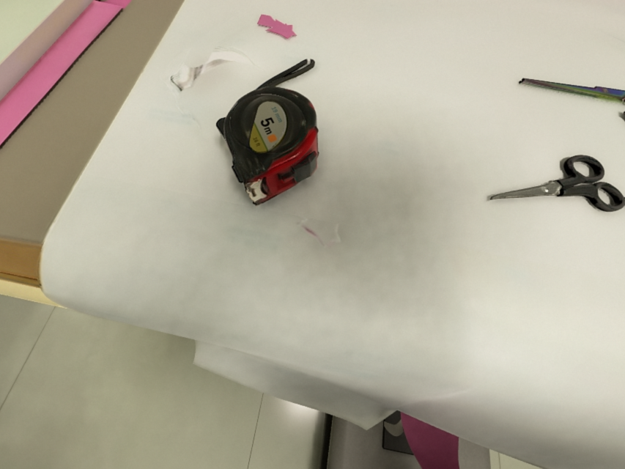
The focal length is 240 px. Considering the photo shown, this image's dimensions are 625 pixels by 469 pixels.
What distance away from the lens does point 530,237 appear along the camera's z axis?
20.7 centimetres

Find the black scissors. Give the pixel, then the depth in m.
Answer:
(616, 197), 0.226 m

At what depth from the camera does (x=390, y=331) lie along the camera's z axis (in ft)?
0.561

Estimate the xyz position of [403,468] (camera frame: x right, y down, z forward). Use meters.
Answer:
(0.251, 0.659, 0.684)

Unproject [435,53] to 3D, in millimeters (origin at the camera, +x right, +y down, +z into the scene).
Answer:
(137, -204, 278)

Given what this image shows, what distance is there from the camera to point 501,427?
9.90 inches

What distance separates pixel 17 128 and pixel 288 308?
275 millimetres

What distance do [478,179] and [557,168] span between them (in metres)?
0.082

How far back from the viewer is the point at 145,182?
0.598 feet

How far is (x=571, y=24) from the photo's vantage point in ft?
1.070

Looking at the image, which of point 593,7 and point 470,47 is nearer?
point 470,47

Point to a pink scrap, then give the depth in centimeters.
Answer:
(263, 19), 26.4 centimeters

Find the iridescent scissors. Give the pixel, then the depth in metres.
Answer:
(615, 94), 0.275 metres

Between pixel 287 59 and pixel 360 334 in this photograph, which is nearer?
pixel 360 334

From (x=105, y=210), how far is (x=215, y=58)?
18.5 centimetres

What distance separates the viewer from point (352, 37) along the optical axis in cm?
27.2

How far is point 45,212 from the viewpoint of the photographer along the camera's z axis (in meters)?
0.165

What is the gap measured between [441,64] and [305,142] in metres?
0.218

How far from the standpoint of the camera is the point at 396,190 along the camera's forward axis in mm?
207

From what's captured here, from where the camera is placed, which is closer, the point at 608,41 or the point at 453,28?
the point at 453,28
